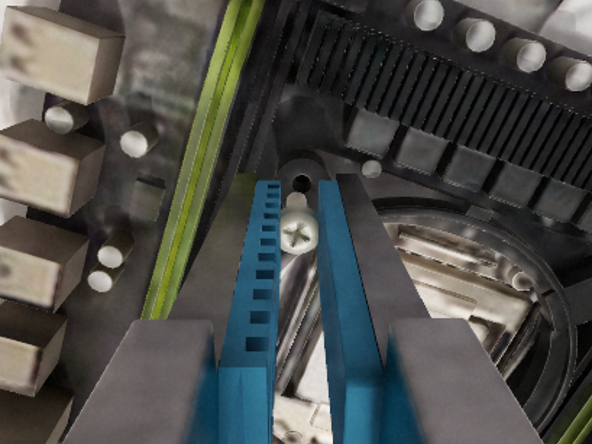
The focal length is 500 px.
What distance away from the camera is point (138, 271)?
0.132 meters

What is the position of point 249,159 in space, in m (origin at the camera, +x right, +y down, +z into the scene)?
(-0.010, -0.014, 0.113)

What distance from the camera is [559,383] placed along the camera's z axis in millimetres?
131

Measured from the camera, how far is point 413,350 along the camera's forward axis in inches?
1.34

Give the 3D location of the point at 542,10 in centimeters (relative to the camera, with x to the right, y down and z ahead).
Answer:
(5.8, -5.0, 11.6)

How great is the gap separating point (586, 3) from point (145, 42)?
9.7cm

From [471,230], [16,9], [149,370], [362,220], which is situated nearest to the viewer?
[149,370]

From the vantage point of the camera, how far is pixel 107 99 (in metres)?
0.115

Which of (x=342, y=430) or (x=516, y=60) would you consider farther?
(x=516, y=60)

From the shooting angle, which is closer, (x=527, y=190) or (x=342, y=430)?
(x=342, y=430)

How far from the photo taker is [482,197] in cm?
12.3

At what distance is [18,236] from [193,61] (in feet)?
0.187

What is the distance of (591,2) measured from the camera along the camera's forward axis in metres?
0.109

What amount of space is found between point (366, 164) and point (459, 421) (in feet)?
0.295

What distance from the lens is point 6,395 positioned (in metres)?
0.139

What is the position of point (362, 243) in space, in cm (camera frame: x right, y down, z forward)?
(0.8, 0.3, 6.1)

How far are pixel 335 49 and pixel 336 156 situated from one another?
0.029 metres

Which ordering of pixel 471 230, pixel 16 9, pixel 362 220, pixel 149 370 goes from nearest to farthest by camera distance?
pixel 149 370
pixel 362 220
pixel 16 9
pixel 471 230

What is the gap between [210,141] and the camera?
0.367 feet

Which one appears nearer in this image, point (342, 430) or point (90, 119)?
point (342, 430)

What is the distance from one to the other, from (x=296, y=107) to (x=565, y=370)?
0.095 metres

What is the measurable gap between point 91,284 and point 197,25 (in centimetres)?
6.6

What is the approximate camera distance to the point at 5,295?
4.61 inches
